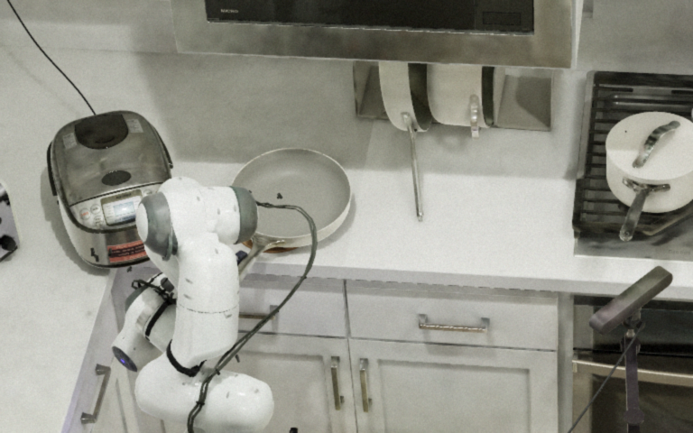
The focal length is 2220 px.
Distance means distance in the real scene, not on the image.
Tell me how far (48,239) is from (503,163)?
0.97 meters

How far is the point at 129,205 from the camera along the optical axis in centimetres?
445.8

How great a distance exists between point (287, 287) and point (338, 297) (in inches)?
4.30

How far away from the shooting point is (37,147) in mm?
4859

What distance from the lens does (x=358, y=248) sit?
4571mm

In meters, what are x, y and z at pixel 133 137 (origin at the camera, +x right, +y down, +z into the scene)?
(-0.435, -0.162, 4.548)

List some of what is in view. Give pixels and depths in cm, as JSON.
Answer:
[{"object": "pan rack", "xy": [537, 112], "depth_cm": 482.6}, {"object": "cream pot", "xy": [620, 181], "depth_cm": 448.1}, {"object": "drawer", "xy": [384, 317], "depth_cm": 465.7}]

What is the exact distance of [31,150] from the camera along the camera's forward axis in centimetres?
485.4

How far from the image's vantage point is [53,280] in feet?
14.97

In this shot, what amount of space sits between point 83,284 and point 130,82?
0.63 metres

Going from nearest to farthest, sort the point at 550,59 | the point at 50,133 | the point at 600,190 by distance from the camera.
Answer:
1. the point at 550,59
2. the point at 600,190
3. the point at 50,133

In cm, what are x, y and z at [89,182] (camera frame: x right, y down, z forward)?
(-51.7, -6.8, 447.5)

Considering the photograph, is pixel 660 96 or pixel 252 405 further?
pixel 660 96

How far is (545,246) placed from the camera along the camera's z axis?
4539 millimetres

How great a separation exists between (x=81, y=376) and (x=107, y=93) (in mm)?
829

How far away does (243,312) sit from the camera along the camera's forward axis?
4673mm

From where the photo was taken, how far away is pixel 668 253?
4495 mm

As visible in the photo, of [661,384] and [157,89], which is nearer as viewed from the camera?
[661,384]
